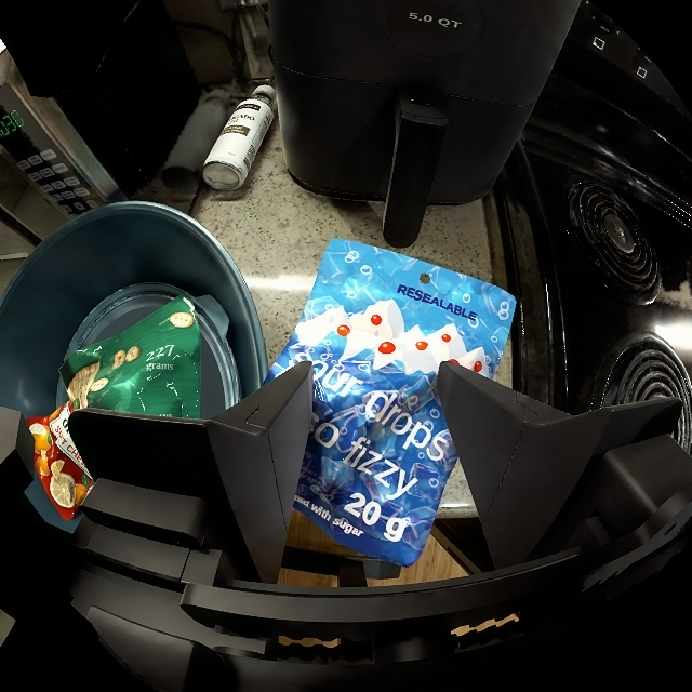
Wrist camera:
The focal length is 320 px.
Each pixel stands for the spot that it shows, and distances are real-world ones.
A straight line from point (375, 478) to point (318, 109) would be 0.271 meters long.
Point (201, 41) has a depth from the camera of 0.208 meters.
Seen from the camera, the white bottle near (244, 137) lies at a depth of 0.302 meters.
The distance between the lens and point (425, 373) is 0.112 meters.
The z-distance from the camera to the air fryer basket near (417, 167) is 0.204 meters.
The distance from the camera to point (589, 488) is 0.043 meters.
